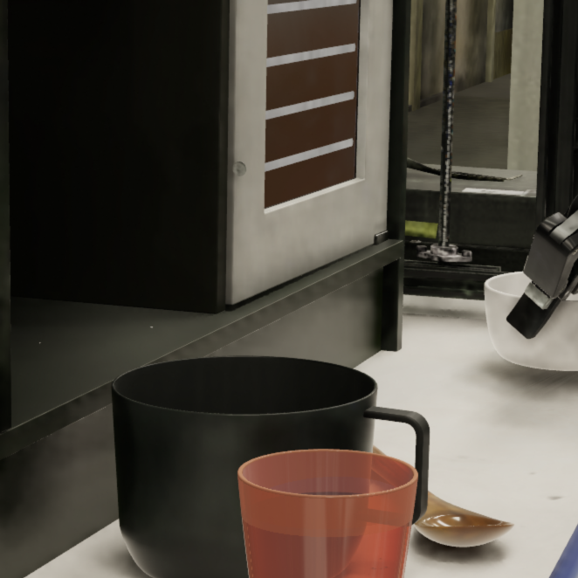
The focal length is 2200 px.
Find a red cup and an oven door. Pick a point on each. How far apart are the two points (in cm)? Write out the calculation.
Red cup: at (358, 530), depth: about 88.7 cm
Oven door: at (284, 118), depth: about 134.3 cm
Offset in the image plane: about 22.0 cm
Depth offset = 134.3 - 88.7 = 45.6 cm
Straight-line distance = sqrt(offset in the image plane^2 + depth offset^2) = sqrt(22.0^2 + 45.6^2) = 50.6 cm
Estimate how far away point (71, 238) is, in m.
1.274
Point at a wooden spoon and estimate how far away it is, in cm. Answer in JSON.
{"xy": [460, 525], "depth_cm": 111.0}
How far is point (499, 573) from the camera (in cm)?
106.2
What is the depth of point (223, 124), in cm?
124.1
